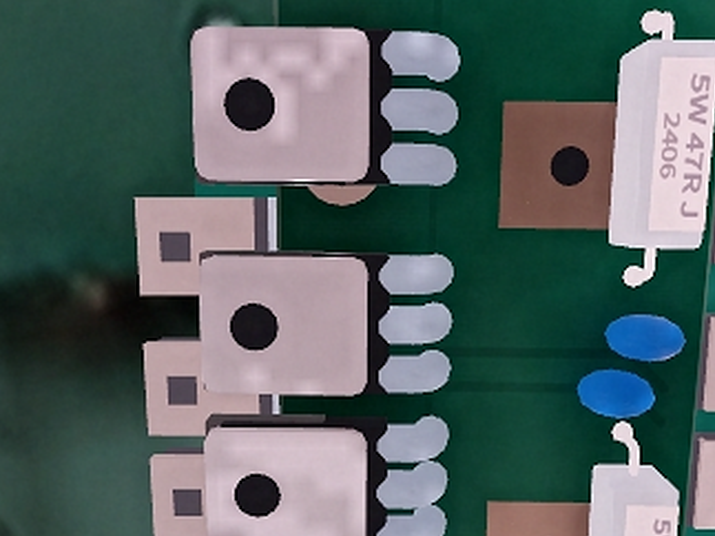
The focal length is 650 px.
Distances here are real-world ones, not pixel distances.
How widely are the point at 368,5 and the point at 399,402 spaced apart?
4.3 cm

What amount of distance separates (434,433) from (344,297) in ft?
0.058

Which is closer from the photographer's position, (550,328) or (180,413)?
(550,328)

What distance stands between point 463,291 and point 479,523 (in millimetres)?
28

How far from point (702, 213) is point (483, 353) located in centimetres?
2.6

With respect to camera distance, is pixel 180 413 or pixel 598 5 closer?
pixel 598 5

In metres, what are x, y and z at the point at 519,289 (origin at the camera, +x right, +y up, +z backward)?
(0.018, -0.002, -0.072)

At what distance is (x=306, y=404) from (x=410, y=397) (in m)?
0.012

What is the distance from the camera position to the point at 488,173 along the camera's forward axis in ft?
0.232

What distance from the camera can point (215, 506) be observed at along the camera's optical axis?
6.9 centimetres

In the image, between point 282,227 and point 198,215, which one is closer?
point 282,227

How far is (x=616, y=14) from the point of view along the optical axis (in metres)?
0.069

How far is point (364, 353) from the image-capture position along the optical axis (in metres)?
0.066

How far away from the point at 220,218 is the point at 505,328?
4.6cm

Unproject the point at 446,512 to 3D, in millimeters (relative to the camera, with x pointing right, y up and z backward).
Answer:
(10, -29, -74)

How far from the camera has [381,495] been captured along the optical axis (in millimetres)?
68

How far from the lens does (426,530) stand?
0.226 ft

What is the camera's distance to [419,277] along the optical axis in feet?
0.215

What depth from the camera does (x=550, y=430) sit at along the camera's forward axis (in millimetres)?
73

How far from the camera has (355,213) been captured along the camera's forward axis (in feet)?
0.235

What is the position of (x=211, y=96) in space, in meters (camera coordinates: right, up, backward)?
(-0.014, 0.016, -0.065)
